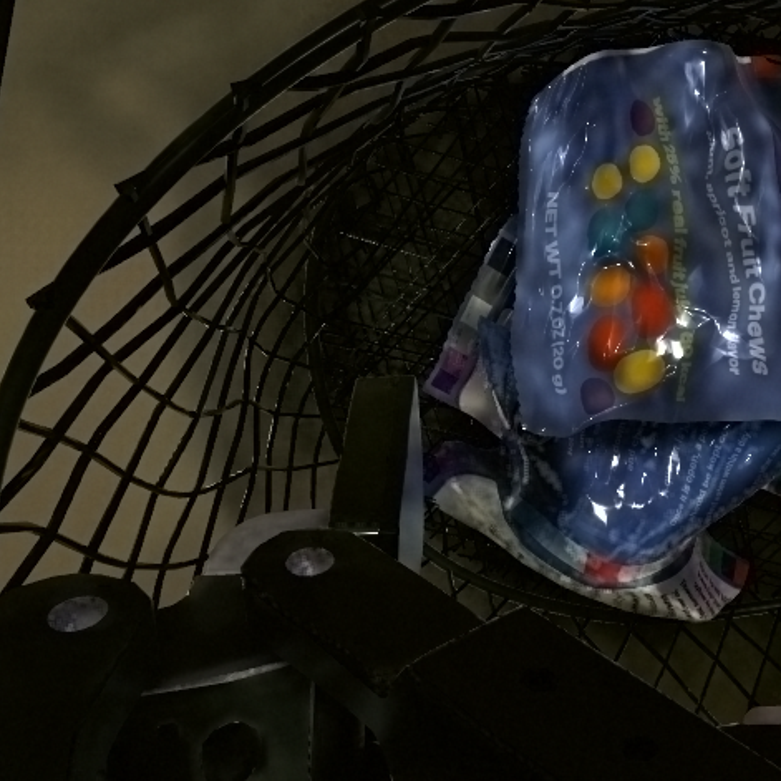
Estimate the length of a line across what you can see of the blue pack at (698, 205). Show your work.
True span ≈ 6.3 cm
Edges: (691, 39), (709, 420)
Span in pixels = √((709 - 691)² + (420 - 39)²) = 381 px
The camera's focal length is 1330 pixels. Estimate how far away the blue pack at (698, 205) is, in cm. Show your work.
Distance from the camera = focal length × true span / span in pixels = 1330 × 6.3 / 381 = 22.0 cm
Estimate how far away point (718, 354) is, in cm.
22.0
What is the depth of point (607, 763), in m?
0.083
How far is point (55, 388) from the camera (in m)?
0.263
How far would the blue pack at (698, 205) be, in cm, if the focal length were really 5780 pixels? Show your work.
Distance from the camera = focal length × true span / span in pixels = 5780 × 6.3 / 381 = 95.6 cm
